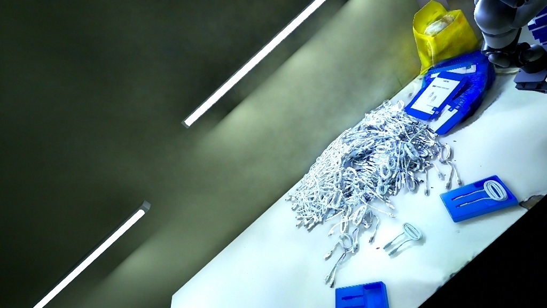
<question>What's the depth to the yellow bag seen at (444, 32)?</question>
<answer>99.1 centimeters from the camera.</answer>
<question>Depth estimate for pixel (433, 158), please.</question>
<answer>About 87.5 centimeters from the camera.</answer>
<question>From the viewpoint of this shot, is pixel (364, 159) under 70 centimeters away?</question>
<answer>No.</answer>
<question>Could you estimate how far pixel (423, 25) is from the camera?</question>
<answer>Depth: 107.5 centimeters.</answer>
<question>Tell me the distance from the viewpoint to pixel (521, 5).</question>
<answer>It's about 40.0 centimeters away.</answer>
<question>depth from camera for pixel (304, 179)</question>
<answer>About 124.5 centimeters from the camera.</answer>
